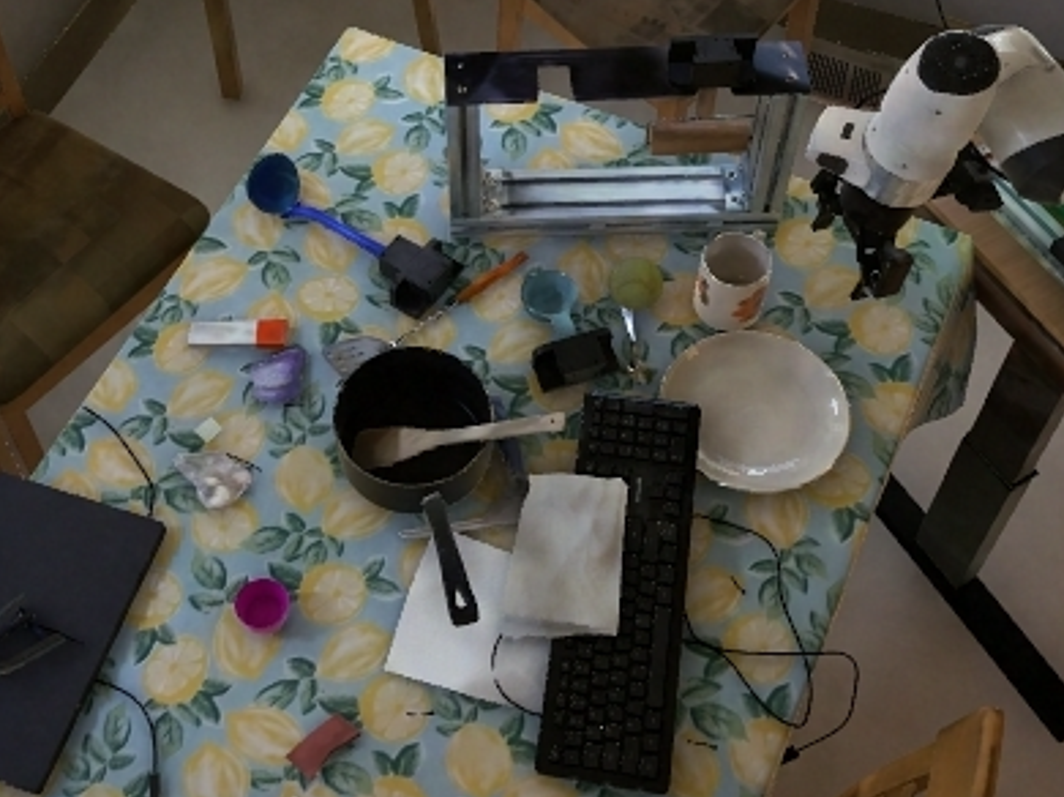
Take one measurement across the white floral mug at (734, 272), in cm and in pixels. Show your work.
Physical size: about 12.1 cm
Edge pixels: (723, 329), (742, 232)
Size in pixels = sqrt((742 - 723)^2 + (329 - 232)^2) = 99 px
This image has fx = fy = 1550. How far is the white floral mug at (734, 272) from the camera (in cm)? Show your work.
Distance = focal length * physical size / size in pixels = 1550 * 12.1 / 99 = 189.4 cm
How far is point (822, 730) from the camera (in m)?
2.372
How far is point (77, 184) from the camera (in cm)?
251.4
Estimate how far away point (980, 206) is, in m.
1.533
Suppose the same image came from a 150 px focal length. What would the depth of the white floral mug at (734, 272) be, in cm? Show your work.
Distance = focal length * physical size / size in pixels = 150 * 12.1 / 99 = 18.3 cm
